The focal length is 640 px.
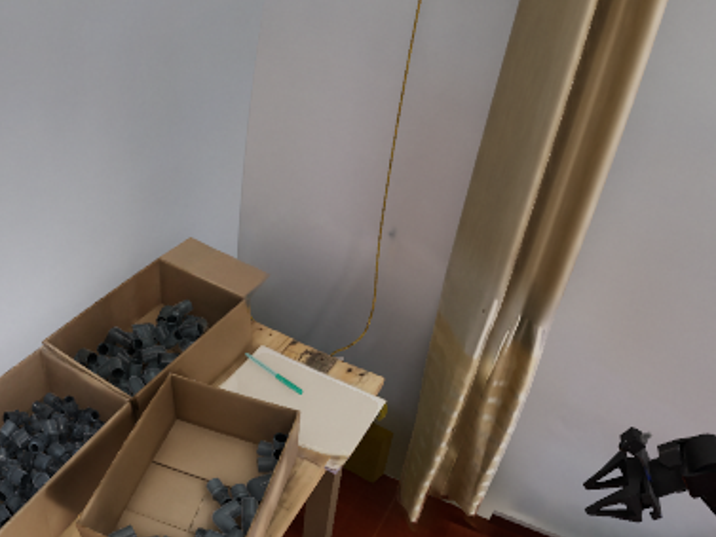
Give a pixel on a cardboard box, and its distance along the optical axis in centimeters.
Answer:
[173,433], 103.1 centimeters

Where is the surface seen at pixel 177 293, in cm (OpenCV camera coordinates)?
(-36.9, 5.2, 127.1)

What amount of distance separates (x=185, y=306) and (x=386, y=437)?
689 millimetres

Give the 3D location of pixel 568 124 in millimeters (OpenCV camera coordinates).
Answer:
(353, -245, 1017)

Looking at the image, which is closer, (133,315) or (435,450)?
(133,315)

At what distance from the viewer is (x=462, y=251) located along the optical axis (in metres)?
1.175

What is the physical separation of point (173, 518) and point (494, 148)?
2.599ft

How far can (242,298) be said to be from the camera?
1.204m

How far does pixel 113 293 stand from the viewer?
1.153 meters

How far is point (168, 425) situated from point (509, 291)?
2.242 feet

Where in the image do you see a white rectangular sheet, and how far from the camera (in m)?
(323,425), 1.103 m

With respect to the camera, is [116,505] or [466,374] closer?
[116,505]

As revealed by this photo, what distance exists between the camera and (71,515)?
2.788 ft

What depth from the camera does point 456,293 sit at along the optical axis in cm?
121.3

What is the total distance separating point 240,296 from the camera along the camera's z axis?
1204 mm

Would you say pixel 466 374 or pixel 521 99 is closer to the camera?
pixel 521 99

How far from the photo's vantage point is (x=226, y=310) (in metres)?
1.230

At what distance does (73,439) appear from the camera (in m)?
0.955

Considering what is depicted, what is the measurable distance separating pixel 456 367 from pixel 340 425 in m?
0.281
